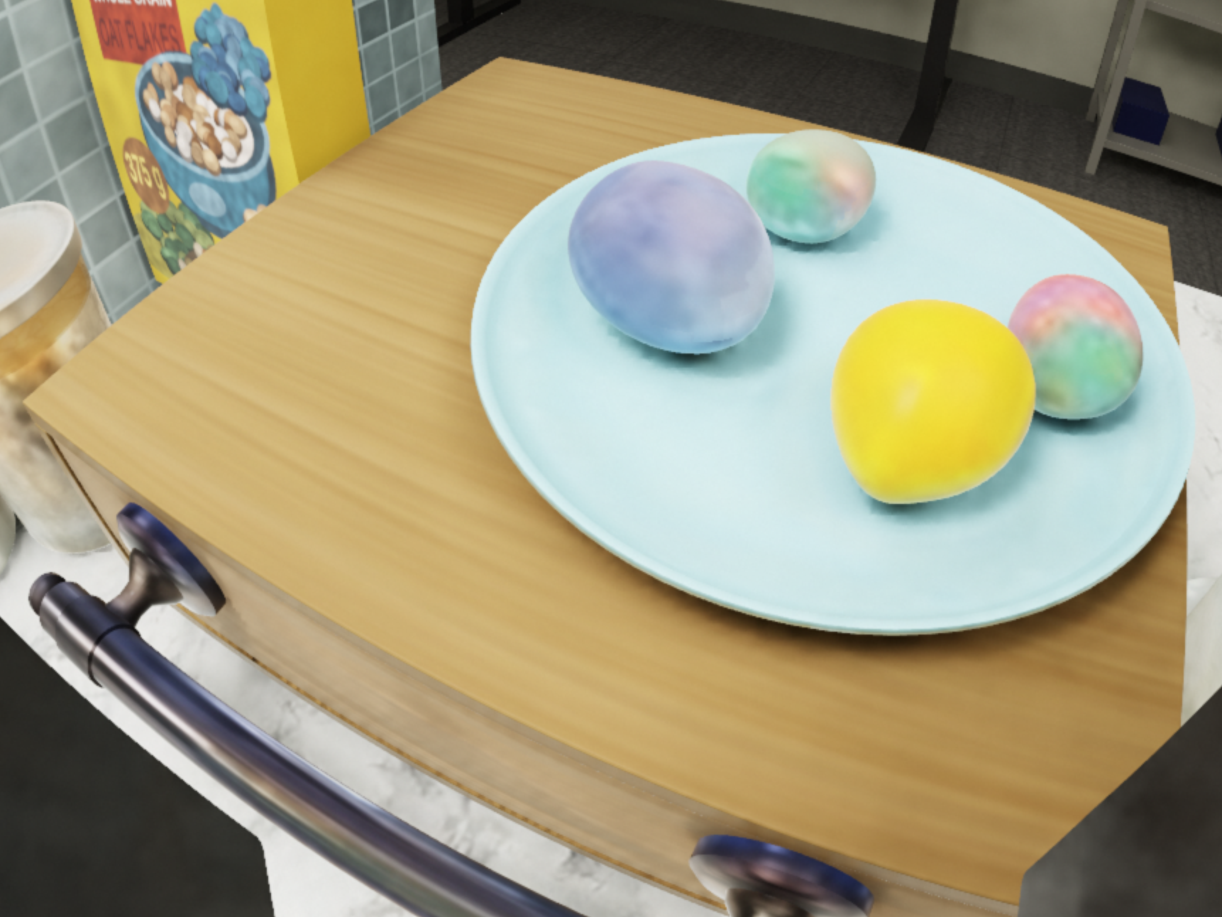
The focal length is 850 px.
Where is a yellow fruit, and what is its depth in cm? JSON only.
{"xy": [931, 364], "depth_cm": 21.5}
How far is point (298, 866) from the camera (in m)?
0.24
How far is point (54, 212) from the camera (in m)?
0.29
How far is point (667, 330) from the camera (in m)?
0.26
